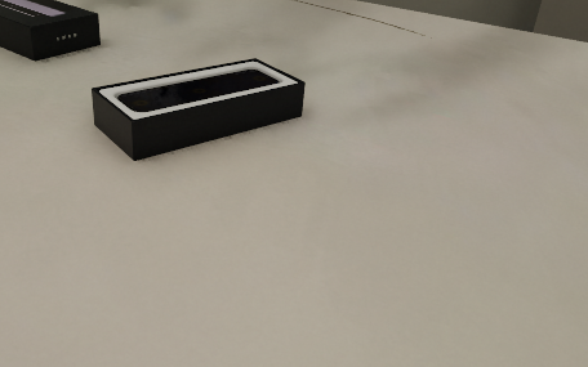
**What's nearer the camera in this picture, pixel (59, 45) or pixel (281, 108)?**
pixel (281, 108)

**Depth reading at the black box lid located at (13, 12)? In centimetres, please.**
about 38.1cm

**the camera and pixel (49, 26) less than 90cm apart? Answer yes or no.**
yes

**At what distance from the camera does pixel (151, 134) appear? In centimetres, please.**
about 26.5cm

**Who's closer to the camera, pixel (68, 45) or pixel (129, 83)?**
pixel (129, 83)

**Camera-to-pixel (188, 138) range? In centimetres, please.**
about 28.0cm

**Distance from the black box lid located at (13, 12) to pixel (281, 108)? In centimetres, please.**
about 21.1cm

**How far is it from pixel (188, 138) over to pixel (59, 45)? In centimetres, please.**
about 16.1cm

